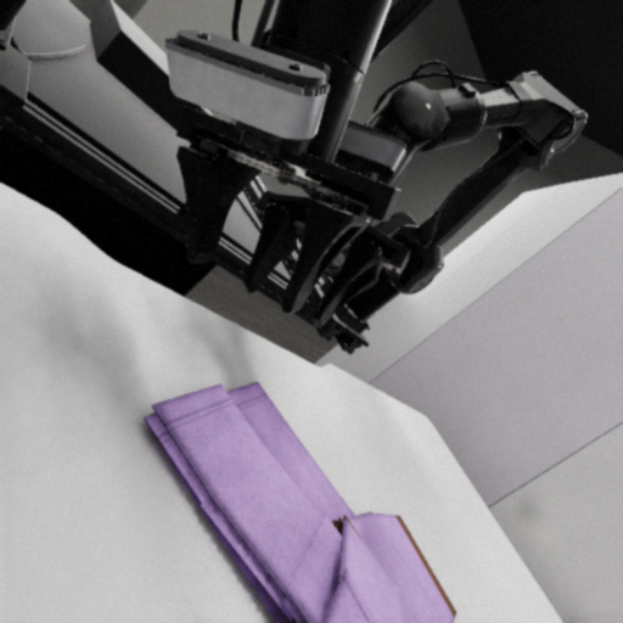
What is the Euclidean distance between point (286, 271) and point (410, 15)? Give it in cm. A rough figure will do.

44 cm

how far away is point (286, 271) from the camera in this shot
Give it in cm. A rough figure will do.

82 cm

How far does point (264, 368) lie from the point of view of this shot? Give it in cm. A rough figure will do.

45 cm

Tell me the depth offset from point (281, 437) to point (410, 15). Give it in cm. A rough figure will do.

12 cm

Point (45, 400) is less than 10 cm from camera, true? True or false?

False

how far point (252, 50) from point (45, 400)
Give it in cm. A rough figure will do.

19 cm

